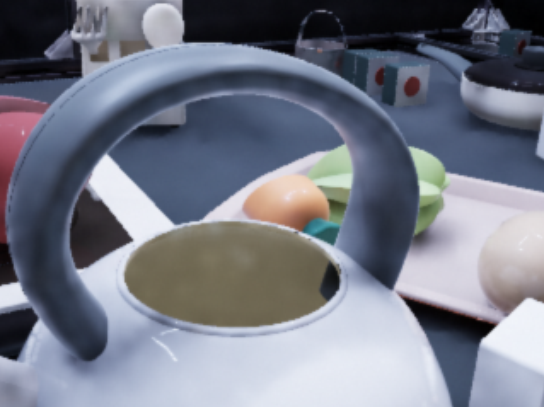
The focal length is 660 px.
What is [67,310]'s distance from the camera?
0.432 feet

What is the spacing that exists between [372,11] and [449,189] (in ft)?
1.734

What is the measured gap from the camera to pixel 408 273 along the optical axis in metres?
0.303

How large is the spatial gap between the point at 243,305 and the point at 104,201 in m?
0.090

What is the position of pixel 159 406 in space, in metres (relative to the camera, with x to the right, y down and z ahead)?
(-0.022, 0.039, 0.129)

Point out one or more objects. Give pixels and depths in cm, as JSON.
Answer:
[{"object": "beige egg", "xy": [539, 246], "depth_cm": 24.9}, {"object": "white frying pan", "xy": [524, 114], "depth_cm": 51.4}]

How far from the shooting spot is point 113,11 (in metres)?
0.448

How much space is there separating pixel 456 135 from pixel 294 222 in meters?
0.263

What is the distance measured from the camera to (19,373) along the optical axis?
14.2cm

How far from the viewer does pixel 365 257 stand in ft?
0.578

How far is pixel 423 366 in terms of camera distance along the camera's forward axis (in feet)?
0.511

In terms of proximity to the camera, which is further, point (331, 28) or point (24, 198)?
point (331, 28)

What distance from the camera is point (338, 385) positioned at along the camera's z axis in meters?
0.136

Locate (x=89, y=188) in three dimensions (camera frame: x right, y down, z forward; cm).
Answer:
(-8.3, -0.7, 30.2)

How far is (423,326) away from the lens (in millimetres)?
269

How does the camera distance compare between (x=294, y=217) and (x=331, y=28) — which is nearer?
(x=294, y=217)

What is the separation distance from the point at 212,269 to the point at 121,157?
0.240 meters

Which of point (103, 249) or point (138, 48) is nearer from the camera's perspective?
point (103, 249)
